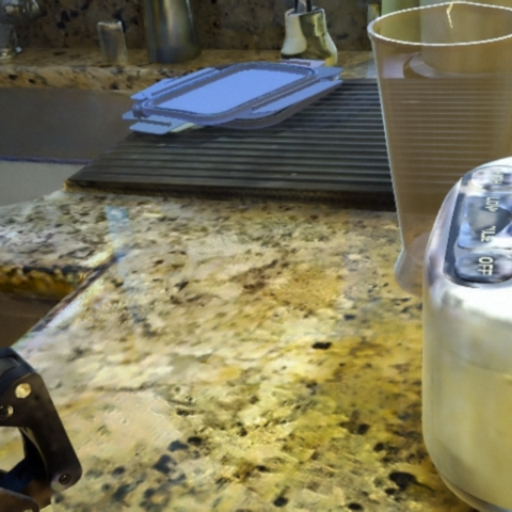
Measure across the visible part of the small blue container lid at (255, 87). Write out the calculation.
Real span ≈ 21.8 cm
Endpoints: (142, 109), (341, 71)
Span in the image = √((341 - 142)² + (109 - 71)²) = 203 px
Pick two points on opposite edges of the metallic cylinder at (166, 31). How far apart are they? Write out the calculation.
Real span ≈ 6.8 cm
Endpoints: (145, 33), (196, 29)
Span in the image = √((196 - 145)² + (33 - 29)²) = 51 px
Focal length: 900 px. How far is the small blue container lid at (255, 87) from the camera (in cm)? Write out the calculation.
Depth = focal length × real span / span in the image = 900 × 21.8 / 203 = 96.7 cm
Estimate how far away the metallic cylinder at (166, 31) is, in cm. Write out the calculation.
Depth = focal length × real span / span in the image = 900 × 6.8 / 51 = 120.0 cm
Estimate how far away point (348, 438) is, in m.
0.497
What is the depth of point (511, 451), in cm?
38.5
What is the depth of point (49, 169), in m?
1.302
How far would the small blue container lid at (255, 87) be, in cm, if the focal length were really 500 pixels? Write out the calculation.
Depth = focal length × real span / span in the image = 500 × 21.8 / 203 = 53.7 cm
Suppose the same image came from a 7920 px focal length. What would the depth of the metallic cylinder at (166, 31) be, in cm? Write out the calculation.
Depth = focal length × real span / span in the image = 7920 × 6.8 / 51 = 1056.0 cm
